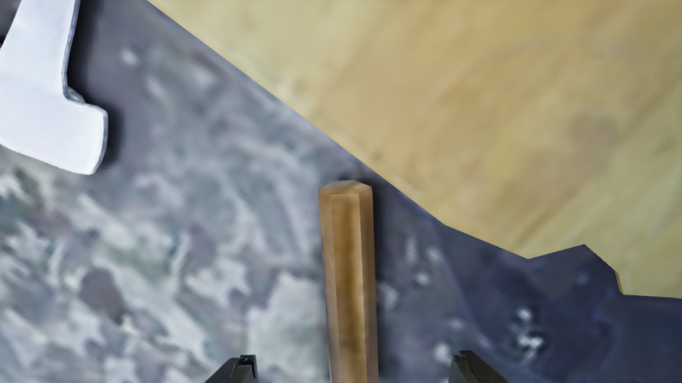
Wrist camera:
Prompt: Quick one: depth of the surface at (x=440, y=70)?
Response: Around 94 millimeters.

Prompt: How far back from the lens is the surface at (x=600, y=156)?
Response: 98 millimeters or so.

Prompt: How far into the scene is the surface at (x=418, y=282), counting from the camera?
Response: The depth is 108 millimeters.

